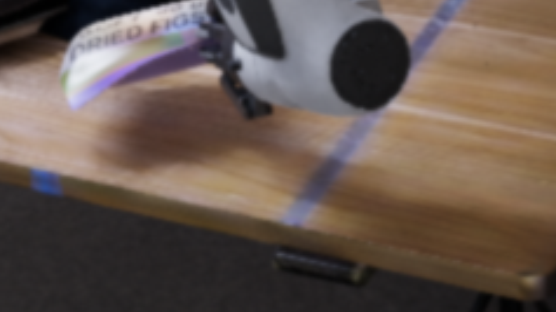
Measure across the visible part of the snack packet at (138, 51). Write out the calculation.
Real size ≈ 6.2 cm
Endpoints: (125, 14), (148, 79)
Apparent size = √((148 - 125)² + (79 - 14)²) = 69 px
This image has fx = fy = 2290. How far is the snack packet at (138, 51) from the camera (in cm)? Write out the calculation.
Depth = focal length · real size / apparent size = 2290 · 6.2 / 69 = 205.8 cm
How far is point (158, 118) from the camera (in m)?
2.137
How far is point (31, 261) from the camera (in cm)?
350.1
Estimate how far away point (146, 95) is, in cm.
218.0
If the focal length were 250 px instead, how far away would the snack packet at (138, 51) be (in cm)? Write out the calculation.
Depth = focal length · real size / apparent size = 250 · 6.2 / 69 = 22.5 cm
